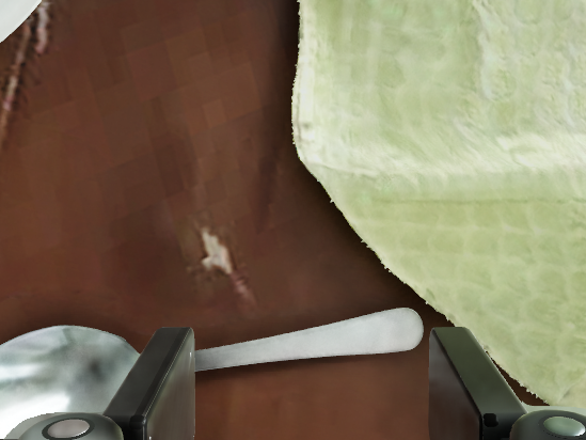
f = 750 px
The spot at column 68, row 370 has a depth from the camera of 8.4 inches.
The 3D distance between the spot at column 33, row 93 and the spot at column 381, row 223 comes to 4.3 inches.
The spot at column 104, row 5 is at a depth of 8.9 inches.
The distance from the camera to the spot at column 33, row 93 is 8.6 inches.
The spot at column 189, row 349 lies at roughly 5.0 inches from the camera.
